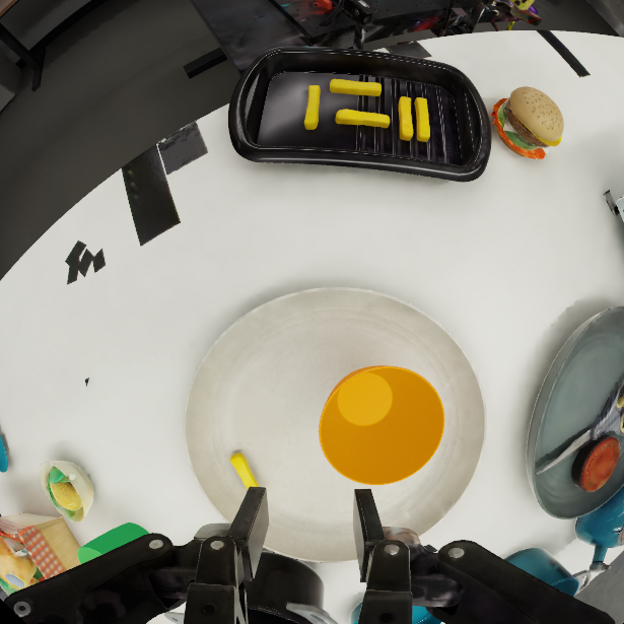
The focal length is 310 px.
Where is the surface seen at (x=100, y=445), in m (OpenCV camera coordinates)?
(-0.238, 0.154, 0.269)

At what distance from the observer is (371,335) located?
253 mm

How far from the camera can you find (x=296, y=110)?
26.3 cm

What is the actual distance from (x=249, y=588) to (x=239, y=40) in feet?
1.917

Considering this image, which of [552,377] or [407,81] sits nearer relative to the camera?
[552,377]

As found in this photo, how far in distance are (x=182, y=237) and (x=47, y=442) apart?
1.092 ft

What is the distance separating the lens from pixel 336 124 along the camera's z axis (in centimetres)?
26.1

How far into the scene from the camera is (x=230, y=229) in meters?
0.266

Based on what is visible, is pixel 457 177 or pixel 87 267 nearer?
pixel 457 177

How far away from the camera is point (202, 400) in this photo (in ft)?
0.796

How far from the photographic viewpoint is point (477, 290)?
25.4cm

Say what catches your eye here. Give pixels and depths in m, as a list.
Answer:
- red round container (594, 462): 0.216 m
- teal kettle (580, 522): 0.225 m
- orange cup (371, 435): 0.232 m
- scissors (599, 428): 0.225 m
- hamburger (522, 117): 0.206 m

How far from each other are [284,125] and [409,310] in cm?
21.3

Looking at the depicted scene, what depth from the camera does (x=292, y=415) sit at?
25.3cm

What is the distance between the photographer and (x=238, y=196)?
266 millimetres

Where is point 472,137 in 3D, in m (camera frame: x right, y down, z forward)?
(0.153, -0.165, 0.232)

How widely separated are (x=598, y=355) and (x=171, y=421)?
18.12 inches

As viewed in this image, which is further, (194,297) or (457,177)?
(194,297)
